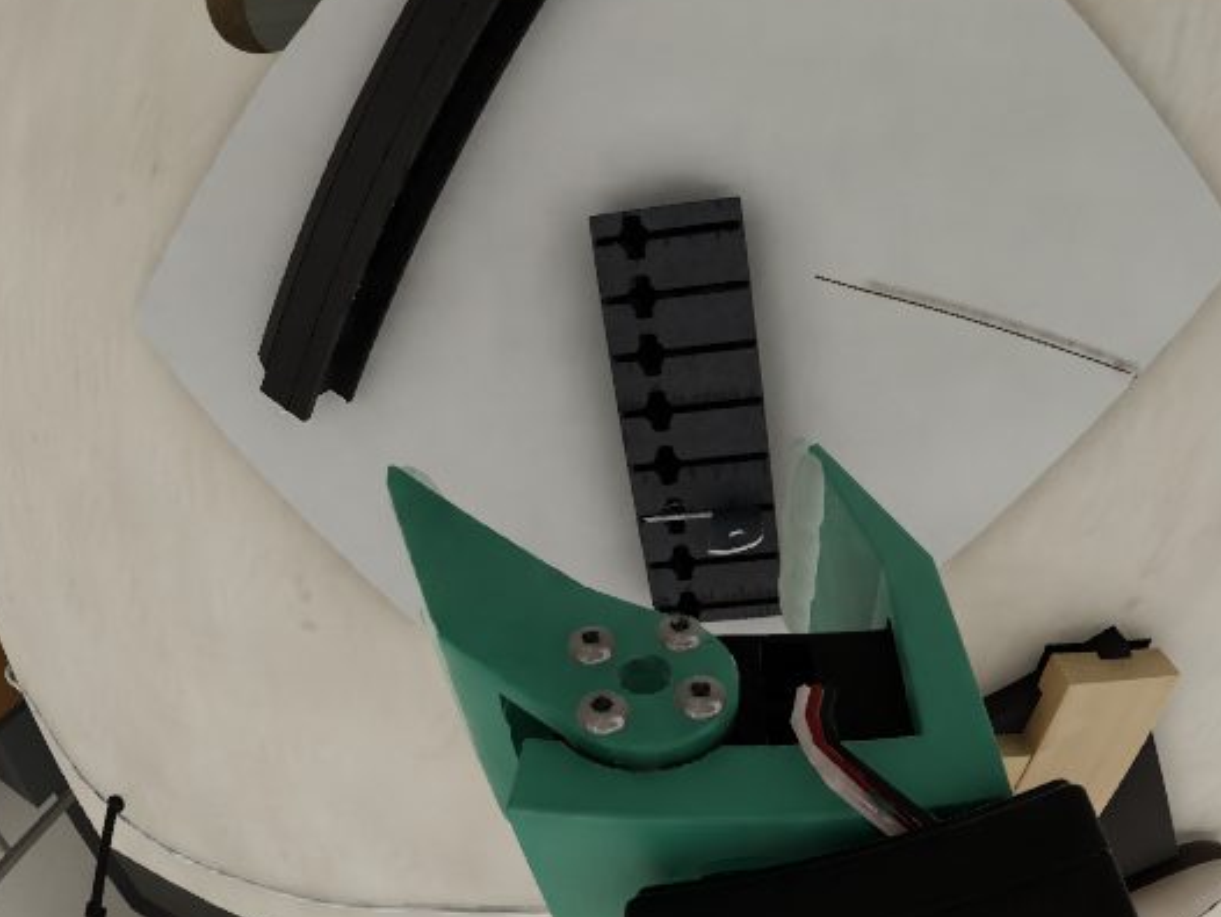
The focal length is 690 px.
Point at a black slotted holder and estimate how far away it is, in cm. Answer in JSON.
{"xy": [697, 374], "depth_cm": 17.4}
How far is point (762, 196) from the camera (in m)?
0.18
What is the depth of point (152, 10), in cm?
18.3
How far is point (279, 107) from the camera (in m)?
0.18
